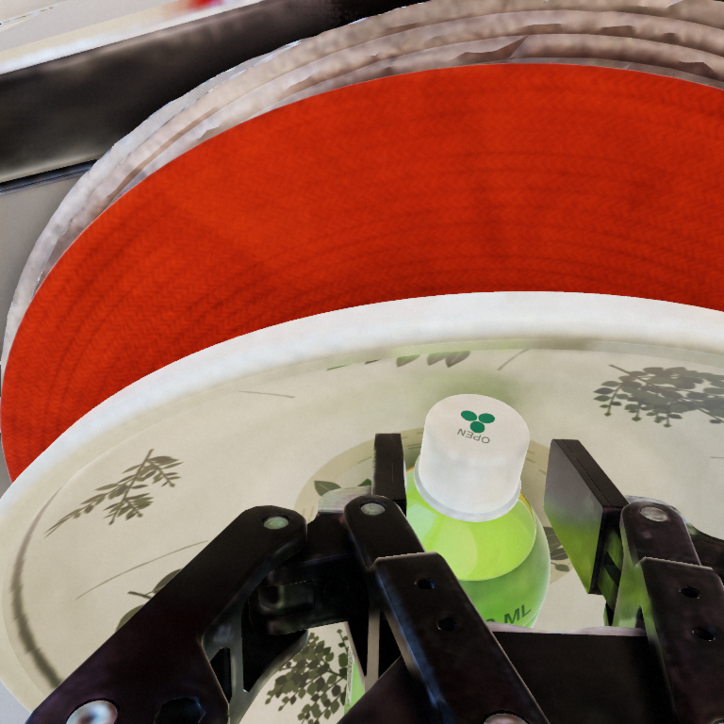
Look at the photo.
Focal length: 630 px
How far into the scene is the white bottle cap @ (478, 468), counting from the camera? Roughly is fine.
Its depth is about 0.17 metres.

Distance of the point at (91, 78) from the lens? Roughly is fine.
Roughly 0.17 metres.

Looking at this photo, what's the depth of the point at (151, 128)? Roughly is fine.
Maybe 0.17 metres.

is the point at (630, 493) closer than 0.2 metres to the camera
No

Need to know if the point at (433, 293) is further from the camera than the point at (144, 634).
Yes

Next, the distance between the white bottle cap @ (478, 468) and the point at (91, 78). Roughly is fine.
Around 0.15 metres.

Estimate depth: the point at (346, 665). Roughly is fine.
I'd say 0.32 metres.

